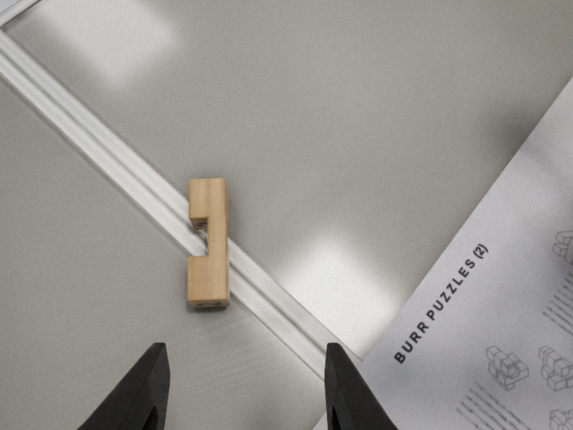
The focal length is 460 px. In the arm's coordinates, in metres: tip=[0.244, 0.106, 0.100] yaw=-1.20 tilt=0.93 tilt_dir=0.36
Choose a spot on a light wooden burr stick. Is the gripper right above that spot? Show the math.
Light wooden burr stick: at (208, 192)
Spot straight below the gripper: (253, 369)
Offset right in the image ≈ -0.023 m
Offset up in the image ≈ 0.083 m
Image right, in the arm's axes = (cos(yaw), sin(yaw)) = (cos(-1.20), sin(-1.20)) = (0.362, -0.932)
Image up, in the arm's axes = (-sin(yaw), cos(yaw)) = (0.932, 0.362)
Move = offset right · image right + offset up · image up = -0.023 · (0.362, -0.932) + 0.083 · (0.932, 0.362) = (0.069, 0.051) m
Target = tip + move = (0.244, 0.106) + (0.069, 0.051) = (0.313, 0.157) m
Distance to move = √(0.069² + 0.051²) = 0.086 m
Lined up (within 0.02 m)? 0.086 ≥ 0.02, so no
